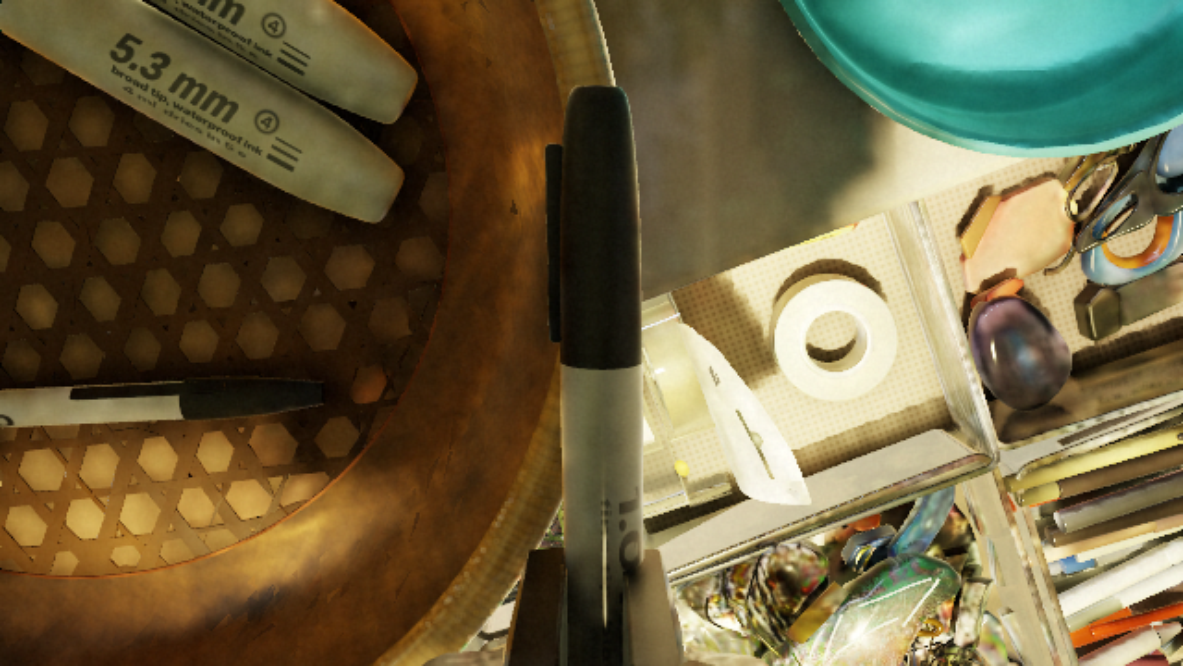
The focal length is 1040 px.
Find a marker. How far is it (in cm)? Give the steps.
Location: (134, 39)
Edges: (179, 134), (227, 50)
Size in pixels = √((227 - 179)² + (134 - 50)²) = 97 px
Real size ≈ 2.0 cm
Distance from the camera = focal length × real size / size in pixels = 1040 × 2.0 / 97 = 21.4 cm
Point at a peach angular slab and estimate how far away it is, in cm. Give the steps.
Location: (1008, 246)
Edges: (959, 260), (1066, 213)
Size in pixels = √((1066 - 959)² + (260 - 213)²) = 117 px
Real size ≈ 4.7 cm
Distance from the camera = focal length × real size / size in pixels = 1040 × 4.7 / 117 = 41.8 cm
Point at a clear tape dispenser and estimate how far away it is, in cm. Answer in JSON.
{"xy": [699, 394], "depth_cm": 40.2}
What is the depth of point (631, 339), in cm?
14.9
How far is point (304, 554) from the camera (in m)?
0.243
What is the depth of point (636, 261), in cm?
14.8
